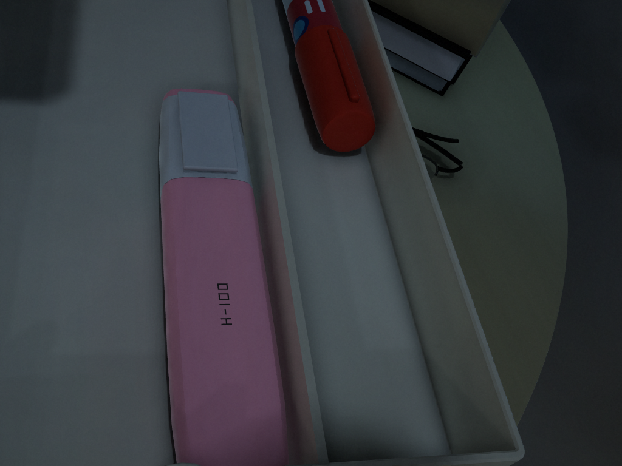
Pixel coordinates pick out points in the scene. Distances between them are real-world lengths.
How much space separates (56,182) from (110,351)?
0.171ft

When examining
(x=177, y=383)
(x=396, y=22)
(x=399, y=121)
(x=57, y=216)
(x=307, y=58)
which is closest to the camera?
(x=177, y=383)

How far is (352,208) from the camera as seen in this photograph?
19.6 cm

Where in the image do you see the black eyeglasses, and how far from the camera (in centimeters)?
[429, 162], 42.7 centimeters

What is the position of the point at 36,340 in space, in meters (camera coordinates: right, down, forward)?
(-0.061, 0.024, 0.147)

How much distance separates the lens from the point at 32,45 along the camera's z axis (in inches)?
8.11

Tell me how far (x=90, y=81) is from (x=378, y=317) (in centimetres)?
11.3

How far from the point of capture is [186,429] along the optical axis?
0.129 m

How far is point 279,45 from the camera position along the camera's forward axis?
0.780 ft

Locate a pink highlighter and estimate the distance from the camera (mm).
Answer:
(206,357), 137 mm

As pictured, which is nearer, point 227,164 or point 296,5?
point 227,164

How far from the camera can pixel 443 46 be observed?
45.4cm

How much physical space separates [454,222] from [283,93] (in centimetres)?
21.6

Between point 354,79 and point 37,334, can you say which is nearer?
point 37,334

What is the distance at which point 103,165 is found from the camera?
0.183 meters

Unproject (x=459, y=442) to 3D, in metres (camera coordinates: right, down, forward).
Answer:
(0.034, 0.048, 0.151)

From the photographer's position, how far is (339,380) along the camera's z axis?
0.159 metres

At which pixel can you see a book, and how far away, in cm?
(407, 42), 46.8 cm

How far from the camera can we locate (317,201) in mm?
195

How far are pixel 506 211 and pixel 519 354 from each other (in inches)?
4.21
